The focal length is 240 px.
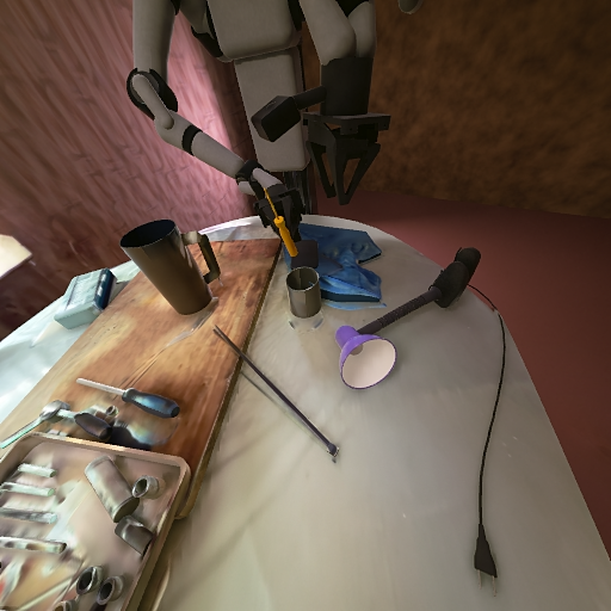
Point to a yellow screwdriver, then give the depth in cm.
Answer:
(282, 223), 44.2 cm

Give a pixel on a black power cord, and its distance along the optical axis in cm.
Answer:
(488, 568), 26.3 cm

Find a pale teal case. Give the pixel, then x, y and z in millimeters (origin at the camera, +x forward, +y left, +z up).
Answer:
(82,292), at (683, 641, 36)

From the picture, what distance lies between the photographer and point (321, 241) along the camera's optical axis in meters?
0.765

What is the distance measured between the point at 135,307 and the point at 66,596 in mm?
526

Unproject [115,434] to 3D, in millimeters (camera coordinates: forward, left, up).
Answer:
(412, 331, -225)

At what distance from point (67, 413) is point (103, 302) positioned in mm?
356

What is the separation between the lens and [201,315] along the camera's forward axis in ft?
1.924

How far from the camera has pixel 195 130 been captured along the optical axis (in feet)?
1.853

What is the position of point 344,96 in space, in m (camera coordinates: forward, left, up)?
(0.253, -0.041, 0.223)

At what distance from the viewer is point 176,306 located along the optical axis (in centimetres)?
57.0

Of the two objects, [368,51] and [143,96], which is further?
[143,96]

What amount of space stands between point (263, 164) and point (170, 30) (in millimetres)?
342

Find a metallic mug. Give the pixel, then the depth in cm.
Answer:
(173, 272), 50.0 cm

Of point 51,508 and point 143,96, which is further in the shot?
point 143,96

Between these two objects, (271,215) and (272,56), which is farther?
(272,56)

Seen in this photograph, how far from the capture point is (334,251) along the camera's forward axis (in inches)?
27.85

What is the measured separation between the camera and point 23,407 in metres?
0.476

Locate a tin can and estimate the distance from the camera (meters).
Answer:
(303, 297), 0.520 meters

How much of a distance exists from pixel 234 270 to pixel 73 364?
426 mm

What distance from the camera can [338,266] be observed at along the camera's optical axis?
64.0 centimetres

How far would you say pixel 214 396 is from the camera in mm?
436

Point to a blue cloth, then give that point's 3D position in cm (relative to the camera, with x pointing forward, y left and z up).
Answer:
(345,264), at (64.2, -10.8, 11.1)
